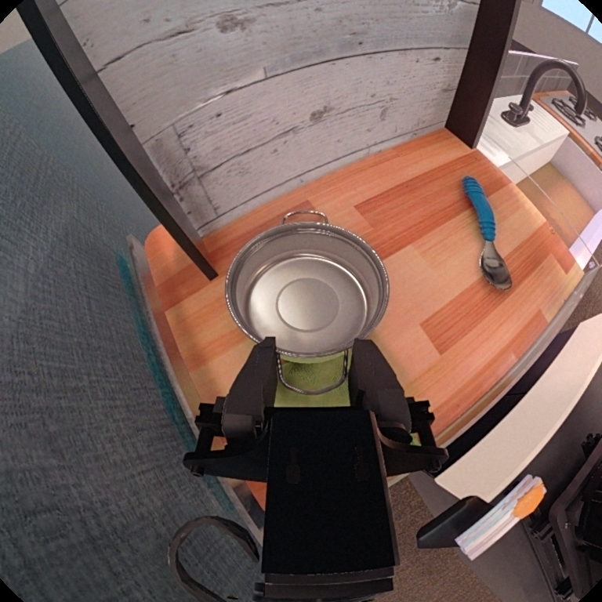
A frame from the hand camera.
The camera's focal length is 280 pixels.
### Can you estimate how far the spot at pixel (343,559) is from the spoon near (493,269)?
1: 35.9 cm 2: 25.0 cm
2: 25.0 cm

### Is the spoon near (493,269) farther from the camera than the spot at pixel (369,584)?
1: No 2: Yes
2: Yes

### Distance of the silver metal pot near (301,288) from the lens?
1: 59.7 cm 2: 28.5 cm 3: 19.7 cm 4: 41.3 cm
3: 19.7 cm

### Measure the straight-line distance from the silver metal pot near (301,288) to the spot at pixel (367,502).
1: 9.1 cm 2: 15.8 cm 3: 27.3 cm 4: 47.4 cm
2: 15.8 cm

